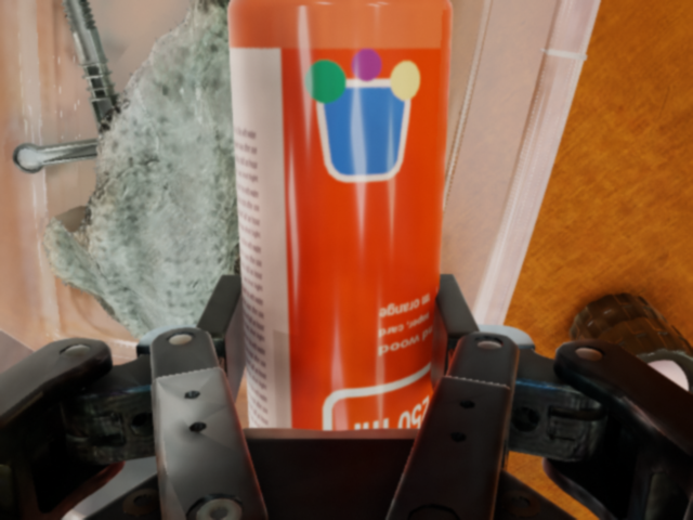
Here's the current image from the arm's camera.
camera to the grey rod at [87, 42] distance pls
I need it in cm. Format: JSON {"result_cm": 33}
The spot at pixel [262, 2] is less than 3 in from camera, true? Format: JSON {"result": false}
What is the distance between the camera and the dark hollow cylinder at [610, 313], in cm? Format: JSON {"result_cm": 40}
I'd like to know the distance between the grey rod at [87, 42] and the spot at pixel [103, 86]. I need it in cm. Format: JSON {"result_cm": 2}
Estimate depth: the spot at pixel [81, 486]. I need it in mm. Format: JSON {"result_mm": 120}
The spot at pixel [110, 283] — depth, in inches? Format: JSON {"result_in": 14}
